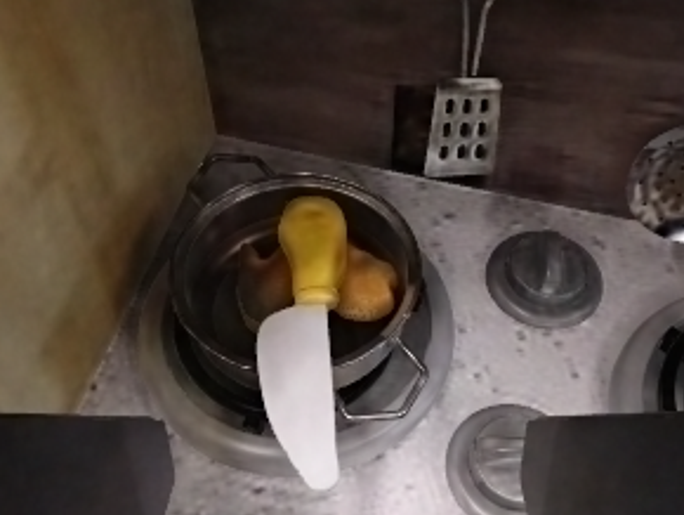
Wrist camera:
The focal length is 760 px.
**Question:** Let me know whether the white utensil at (x=300, y=350) is farther from the camera than 21in. (yes/no)
**Answer:** No

**Question:** what's the real distance the surface at (x=272, y=164) to the stove knob at (x=555, y=268)
Report lengths in inches.
**Answer:** Roughly 6.1in in a straight line.

**Question:** Please tell me the depth of the stove knob at (x=555, y=268) as seen from the camera. Report lengths in inches.
**Answer:** 12.8in, roughly.

